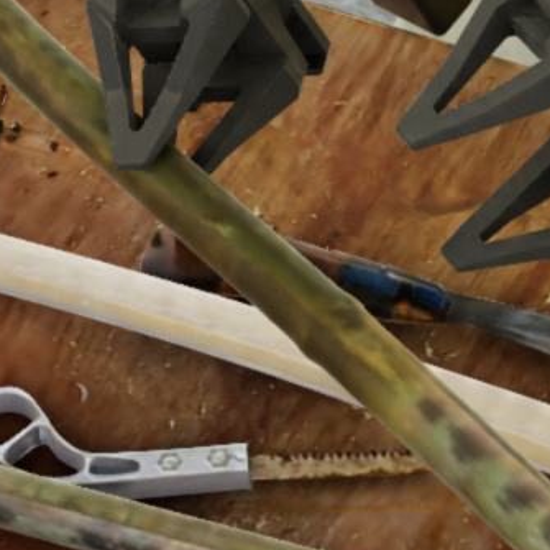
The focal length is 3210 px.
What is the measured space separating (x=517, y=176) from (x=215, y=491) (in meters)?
0.229

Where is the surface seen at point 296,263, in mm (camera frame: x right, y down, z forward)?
(8, -4, 1203)

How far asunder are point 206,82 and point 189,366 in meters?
0.219

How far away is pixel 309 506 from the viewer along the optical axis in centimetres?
139.8

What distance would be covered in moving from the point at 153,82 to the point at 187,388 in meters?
0.177

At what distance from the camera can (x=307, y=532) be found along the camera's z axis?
1.389 m

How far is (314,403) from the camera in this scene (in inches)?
56.51

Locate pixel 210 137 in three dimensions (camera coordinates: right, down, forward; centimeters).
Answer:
(-2.6, -5.5, 129.1)

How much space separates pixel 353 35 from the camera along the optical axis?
1.585 m

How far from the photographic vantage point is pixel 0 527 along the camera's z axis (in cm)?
138.3

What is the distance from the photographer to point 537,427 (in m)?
1.382

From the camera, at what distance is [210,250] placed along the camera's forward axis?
122.6 centimetres

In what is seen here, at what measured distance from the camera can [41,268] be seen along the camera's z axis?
145.3 centimetres

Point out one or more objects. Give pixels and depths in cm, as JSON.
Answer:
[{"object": "long pale pole", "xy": [233, 329], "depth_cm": 142.3}, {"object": "machete", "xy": [412, 297], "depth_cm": 144.9}, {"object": "saw", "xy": [94, 472], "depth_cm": 140.9}]
